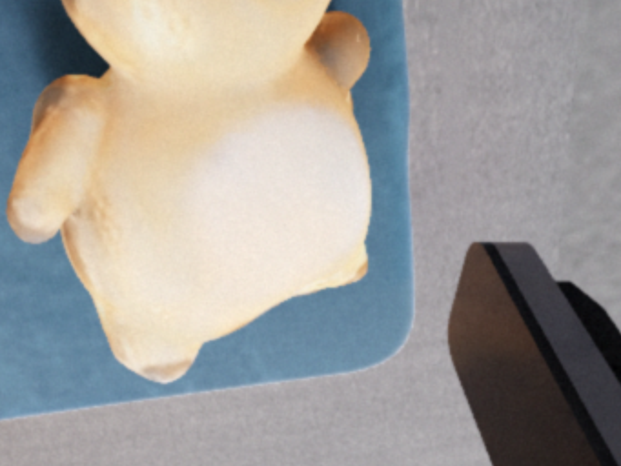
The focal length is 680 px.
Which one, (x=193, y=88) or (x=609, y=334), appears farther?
(x=193, y=88)

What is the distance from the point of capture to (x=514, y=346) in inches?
3.44

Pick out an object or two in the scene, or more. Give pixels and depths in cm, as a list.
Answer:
- yellow plush toy (210, 24): 18.3 cm

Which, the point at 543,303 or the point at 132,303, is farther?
the point at 132,303

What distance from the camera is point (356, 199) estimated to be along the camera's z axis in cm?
24.5

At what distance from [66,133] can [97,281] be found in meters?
0.055

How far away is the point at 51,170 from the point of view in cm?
21.0

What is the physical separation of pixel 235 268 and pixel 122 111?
65 millimetres

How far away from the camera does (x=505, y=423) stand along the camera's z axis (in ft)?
0.298

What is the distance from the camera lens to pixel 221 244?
21.8cm

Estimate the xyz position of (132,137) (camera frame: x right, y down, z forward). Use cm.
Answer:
(-5.9, -3.1, 21.5)

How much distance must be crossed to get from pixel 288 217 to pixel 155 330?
71mm

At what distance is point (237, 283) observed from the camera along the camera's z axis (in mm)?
228

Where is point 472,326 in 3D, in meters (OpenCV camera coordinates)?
(0.022, 0.013, 0.100)

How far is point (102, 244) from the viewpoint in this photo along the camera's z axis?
8.86 inches

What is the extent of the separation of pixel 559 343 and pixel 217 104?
152 millimetres

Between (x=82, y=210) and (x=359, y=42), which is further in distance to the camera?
(x=359, y=42)

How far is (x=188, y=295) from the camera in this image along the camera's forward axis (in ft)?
0.749
